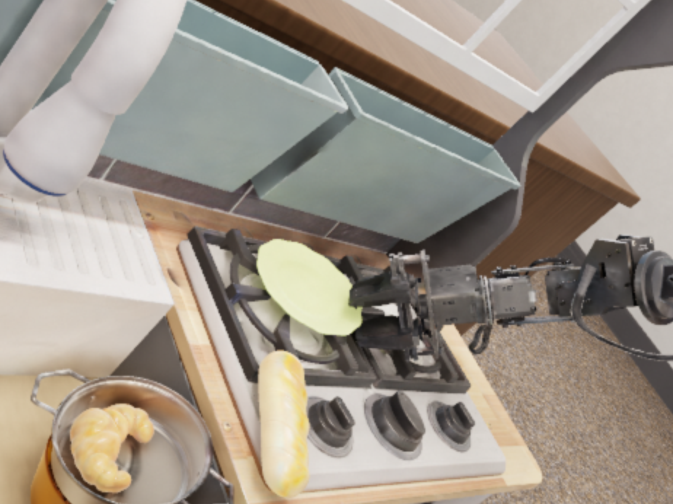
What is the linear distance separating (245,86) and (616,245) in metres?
0.28

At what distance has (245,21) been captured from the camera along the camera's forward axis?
0.73 m

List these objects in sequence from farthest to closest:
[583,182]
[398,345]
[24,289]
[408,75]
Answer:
[583,182]
[408,75]
[398,345]
[24,289]

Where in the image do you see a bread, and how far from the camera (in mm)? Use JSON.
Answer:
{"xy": [286, 423], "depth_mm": 508}

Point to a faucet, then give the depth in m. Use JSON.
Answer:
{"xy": [34, 142], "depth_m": 0.320}

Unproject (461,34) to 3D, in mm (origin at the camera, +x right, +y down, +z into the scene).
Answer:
(199, -348, 1264)

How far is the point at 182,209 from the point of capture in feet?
2.17

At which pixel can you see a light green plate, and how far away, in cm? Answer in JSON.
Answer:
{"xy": [309, 281], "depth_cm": 65.0}

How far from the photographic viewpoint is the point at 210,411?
1.730 feet

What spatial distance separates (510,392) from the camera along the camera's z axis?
216.0 centimetres

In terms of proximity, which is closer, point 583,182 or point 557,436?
point 583,182

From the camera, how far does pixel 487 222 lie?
796 mm

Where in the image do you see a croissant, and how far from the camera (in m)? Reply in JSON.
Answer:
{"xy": [102, 447], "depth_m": 0.483}

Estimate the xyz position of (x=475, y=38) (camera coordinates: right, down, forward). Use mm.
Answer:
(116, -178, 662)

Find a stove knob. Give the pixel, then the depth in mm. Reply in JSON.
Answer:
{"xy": [450, 415], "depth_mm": 677}

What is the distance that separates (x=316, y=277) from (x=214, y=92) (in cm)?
19.6

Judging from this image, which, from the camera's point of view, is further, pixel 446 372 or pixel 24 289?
pixel 446 372

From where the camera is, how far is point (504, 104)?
1107mm

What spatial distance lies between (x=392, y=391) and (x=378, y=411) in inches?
2.08

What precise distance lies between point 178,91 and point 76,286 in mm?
143

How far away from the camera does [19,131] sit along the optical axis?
0.32 m

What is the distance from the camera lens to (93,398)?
20.22 inches
